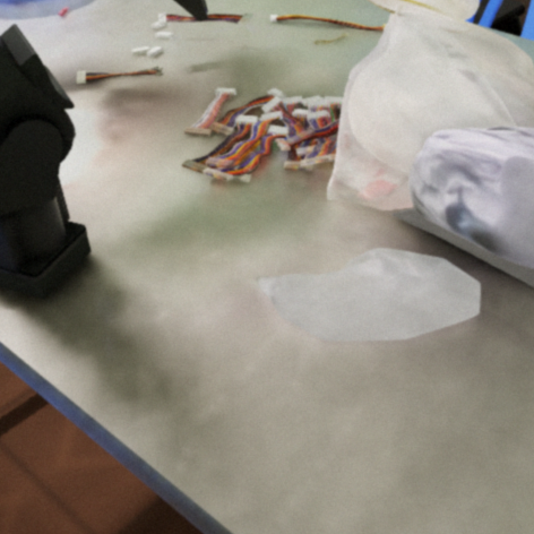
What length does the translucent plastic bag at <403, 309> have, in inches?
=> 5.7 inches.
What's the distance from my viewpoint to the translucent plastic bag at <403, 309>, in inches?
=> 20.2 inches.
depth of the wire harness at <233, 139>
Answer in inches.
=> 27.9 inches.
